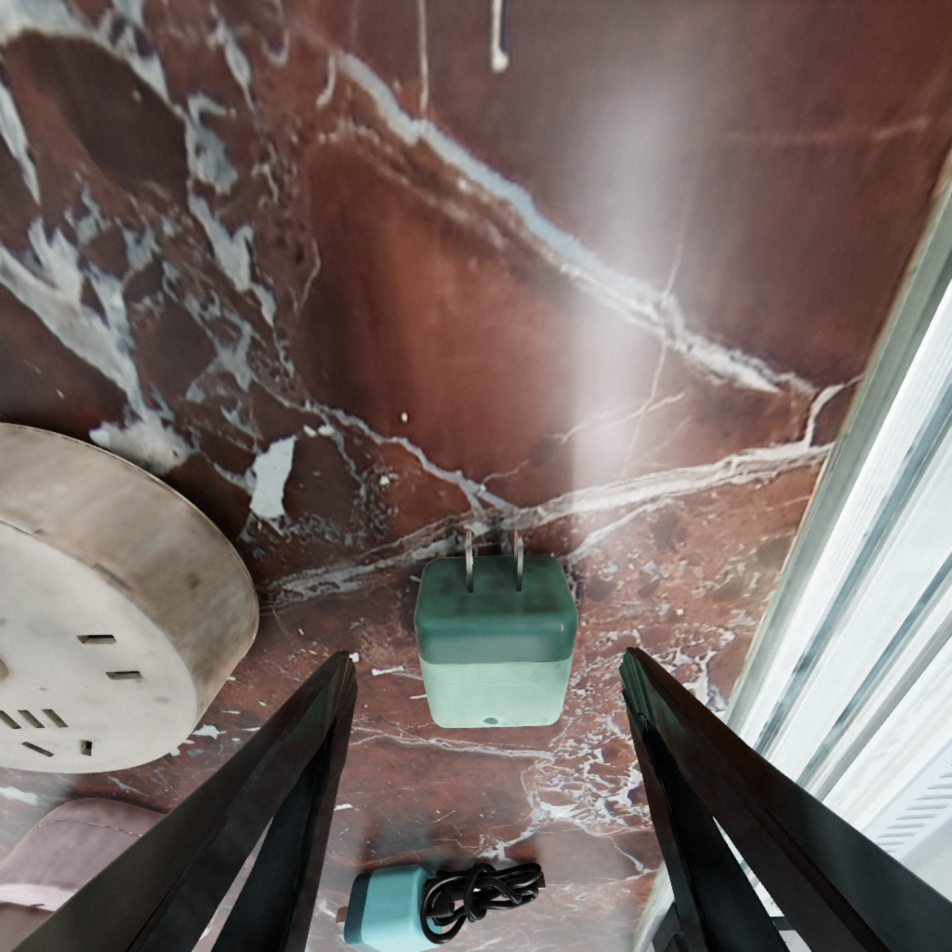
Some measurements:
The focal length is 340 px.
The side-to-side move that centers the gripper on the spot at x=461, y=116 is 0.006 meters to the left.
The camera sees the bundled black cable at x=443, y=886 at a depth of 0.195 meters.
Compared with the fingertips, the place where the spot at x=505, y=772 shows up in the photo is lower.
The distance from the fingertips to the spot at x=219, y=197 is 0.123 meters.
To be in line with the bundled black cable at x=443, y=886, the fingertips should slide 0.022 meters to the left.
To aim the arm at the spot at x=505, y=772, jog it 0.011 meters to the right and 0.108 meters down.
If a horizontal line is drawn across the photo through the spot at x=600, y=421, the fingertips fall below it.
